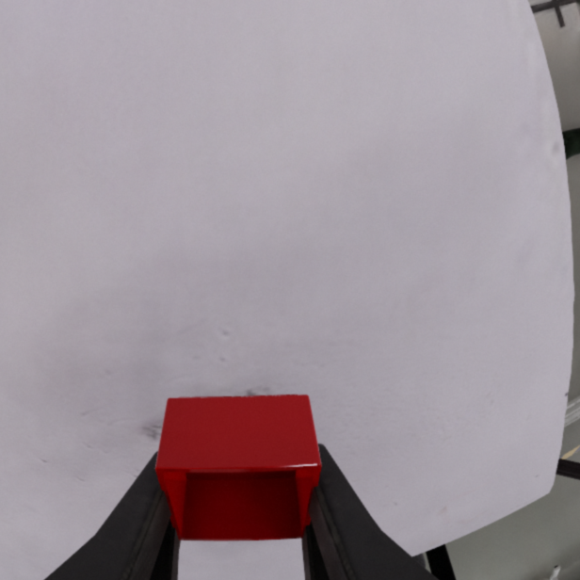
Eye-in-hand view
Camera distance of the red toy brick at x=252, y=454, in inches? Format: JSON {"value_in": 2.9}
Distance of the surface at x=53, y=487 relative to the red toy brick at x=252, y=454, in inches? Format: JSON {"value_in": 6.0}
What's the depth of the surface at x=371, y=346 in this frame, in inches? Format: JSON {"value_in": 5.4}
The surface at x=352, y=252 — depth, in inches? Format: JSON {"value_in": 4.7}
